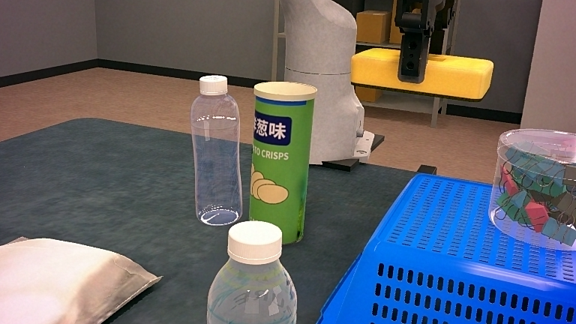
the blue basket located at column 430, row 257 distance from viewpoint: 464 mm.
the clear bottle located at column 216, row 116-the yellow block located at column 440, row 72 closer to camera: The yellow block.
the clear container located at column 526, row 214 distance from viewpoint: 480 mm.
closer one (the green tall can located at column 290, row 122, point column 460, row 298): Point column 460, row 298.
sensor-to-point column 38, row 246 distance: 566 mm.
